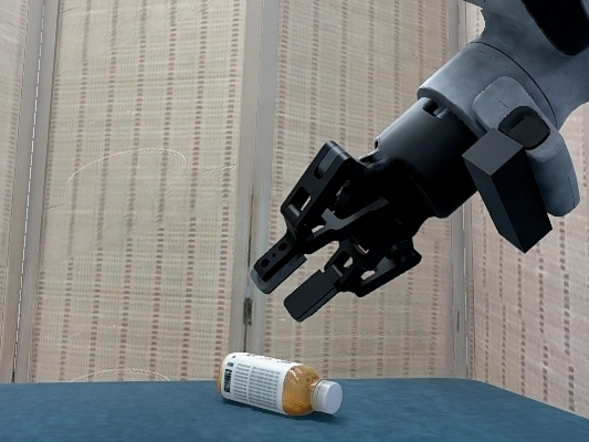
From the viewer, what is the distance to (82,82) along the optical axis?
1218mm

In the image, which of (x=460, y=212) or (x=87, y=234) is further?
(x=460, y=212)

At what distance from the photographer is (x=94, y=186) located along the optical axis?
1.176 m

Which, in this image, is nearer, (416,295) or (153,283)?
(153,283)

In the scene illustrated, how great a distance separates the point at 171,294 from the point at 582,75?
2.814ft

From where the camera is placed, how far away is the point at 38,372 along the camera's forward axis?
45.48 inches

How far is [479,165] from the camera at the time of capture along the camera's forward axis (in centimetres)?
34.0

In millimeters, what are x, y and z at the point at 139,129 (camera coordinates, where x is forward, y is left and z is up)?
(1165, 301, 177)

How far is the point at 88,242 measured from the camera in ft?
3.812

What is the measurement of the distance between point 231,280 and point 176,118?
0.331 meters

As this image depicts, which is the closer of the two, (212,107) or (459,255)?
(212,107)

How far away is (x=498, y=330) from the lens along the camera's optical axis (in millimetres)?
1186

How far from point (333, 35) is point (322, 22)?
3.4 centimetres

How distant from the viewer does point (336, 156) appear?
0.371 meters

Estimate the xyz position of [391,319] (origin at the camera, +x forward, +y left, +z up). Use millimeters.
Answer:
(1198, -196, -199)

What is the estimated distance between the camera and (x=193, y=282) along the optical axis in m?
1.091

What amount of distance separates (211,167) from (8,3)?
1.762ft
